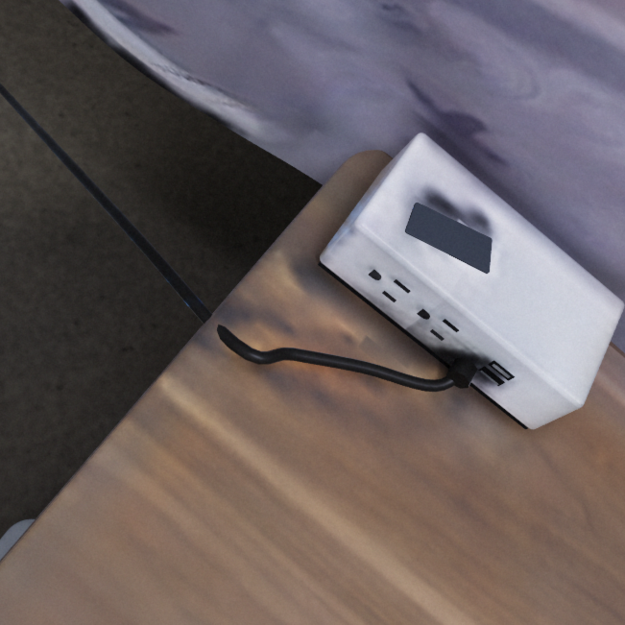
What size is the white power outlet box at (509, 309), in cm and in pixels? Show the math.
True size ≈ 14.1 cm
Endpoints: (364, 194), (595, 377)
Size in the image = √((595 - 364)² + (377 - 194)²) = 295 px
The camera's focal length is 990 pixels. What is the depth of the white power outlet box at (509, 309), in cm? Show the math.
Depth = focal length · true size / size in the image = 990 · 14.1 / 295 = 47.3 cm
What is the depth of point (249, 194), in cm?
149.6
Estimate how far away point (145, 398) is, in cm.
41.2
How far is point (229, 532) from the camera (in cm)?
40.7
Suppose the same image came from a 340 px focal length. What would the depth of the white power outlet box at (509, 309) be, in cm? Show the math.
Depth = focal length · true size / size in the image = 340 · 14.1 / 295 = 16.3 cm
